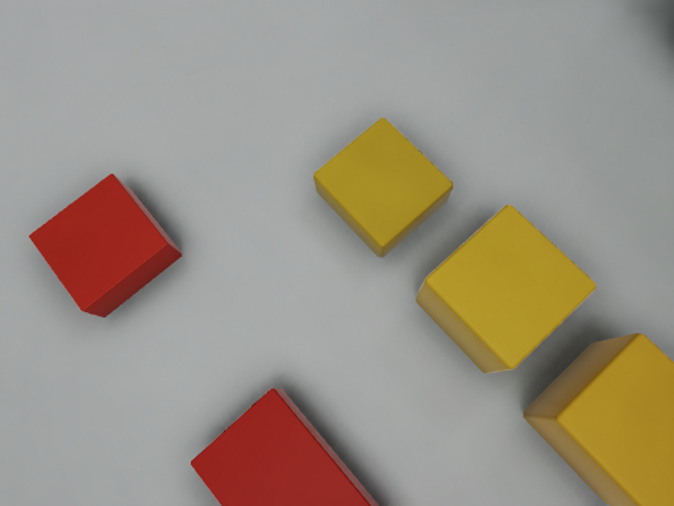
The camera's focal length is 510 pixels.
Input: Is pixel 477,459 more remote from the camera than pixel 311,168?
A. No
B. Yes
Output: A. No
Input: Tell me whether the small red block at 129,251 is closer to the camera than pixel 223,61.
A. No
B. Yes
Output: B. Yes
Input: Which one is farther, camera-wise: the yellow block at 399,178 or pixel 454,30?
A. the yellow block at 399,178
B. pixel 454,30
Output: B. pixel 454,30
Input: Ranking pixel 452,443 and pixel 660,422 by distance from the camera, which comes out farther?
A. pixel 660,422
B. pixel 452,443
Output: B. pixel 452,443
Input: How far is the small red block at 129,251 to the yellow block at 399,178?
A. 78 mm
B. 113 mm
Output: A. 78 mm
Input: How far are pixel 477,459 and pixel 660,422 from each other?
A. 26 mm
B. 45 mm
Output: B. 45 mm
Input: Not the pixel distance, the real one: how far is pixel 570,352 from pixel 311,168?
A. 93 mm
B. 50 mm
Output: A. 93 mm
